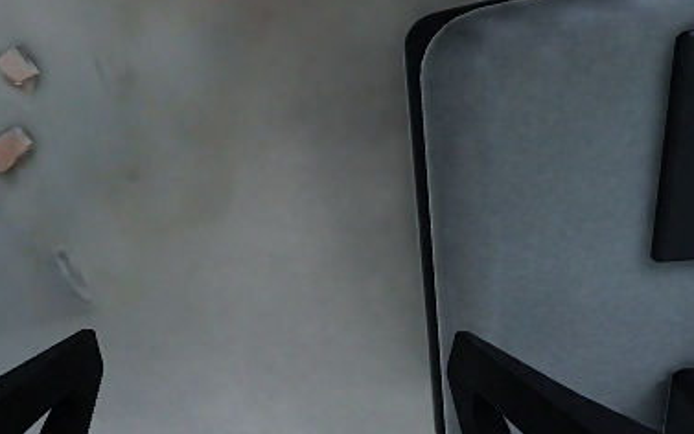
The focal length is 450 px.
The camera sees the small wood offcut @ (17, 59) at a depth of 19.7 in.
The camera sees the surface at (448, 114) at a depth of 13.6 in.
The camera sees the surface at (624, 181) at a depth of 13.6 in.
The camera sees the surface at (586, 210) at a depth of 13.9 in.
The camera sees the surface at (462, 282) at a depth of 15.1 in.
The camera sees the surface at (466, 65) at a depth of 12.9 in.
